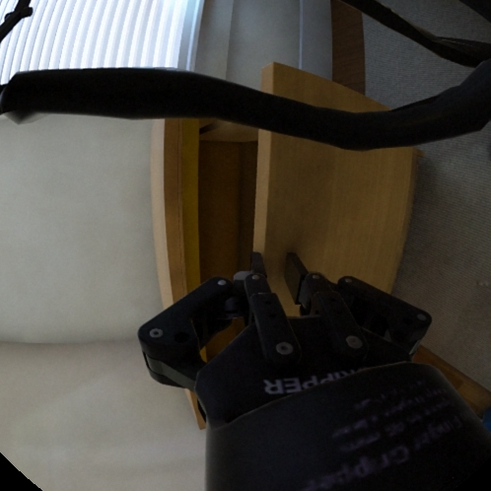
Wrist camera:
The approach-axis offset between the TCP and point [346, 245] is 3 centimeters.
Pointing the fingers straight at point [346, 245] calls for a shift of 7 centimeters right and 0 centimeters up.
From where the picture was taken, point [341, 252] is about 20 centimeters away.
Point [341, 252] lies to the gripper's right.
